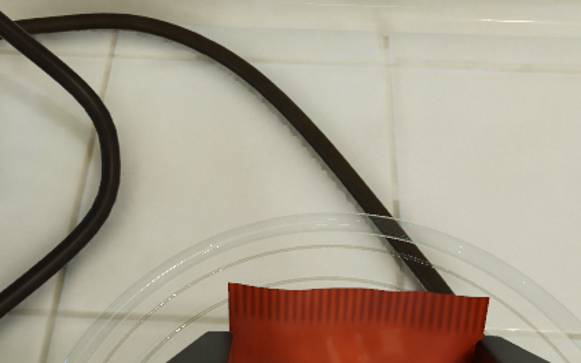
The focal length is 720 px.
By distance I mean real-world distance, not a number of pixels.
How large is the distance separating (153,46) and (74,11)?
1.55 inches

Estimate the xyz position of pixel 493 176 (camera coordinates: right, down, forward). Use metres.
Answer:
(0.073, -0.002, 0.261)

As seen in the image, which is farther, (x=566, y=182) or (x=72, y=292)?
(x=566, y=182)

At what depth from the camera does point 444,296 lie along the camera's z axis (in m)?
0.10

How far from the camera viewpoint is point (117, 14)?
29.1 centimetres

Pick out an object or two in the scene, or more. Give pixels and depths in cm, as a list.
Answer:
- black power cord (272, 94): 27.0 cm

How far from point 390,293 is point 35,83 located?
8.59 inches

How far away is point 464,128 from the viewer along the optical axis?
0.893 ft

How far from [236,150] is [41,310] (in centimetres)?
8.7

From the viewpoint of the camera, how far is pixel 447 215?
252mm

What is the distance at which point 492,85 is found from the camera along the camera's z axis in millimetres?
284

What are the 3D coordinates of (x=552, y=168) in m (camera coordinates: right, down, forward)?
(0.095, -0.005, 0.263)

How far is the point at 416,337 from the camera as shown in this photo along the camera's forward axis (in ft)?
0.34

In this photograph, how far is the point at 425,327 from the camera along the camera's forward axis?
0.10 m

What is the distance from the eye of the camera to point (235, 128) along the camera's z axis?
0.27 m

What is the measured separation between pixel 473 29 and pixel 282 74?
0.273ft

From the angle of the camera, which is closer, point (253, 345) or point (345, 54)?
point (253, 345)
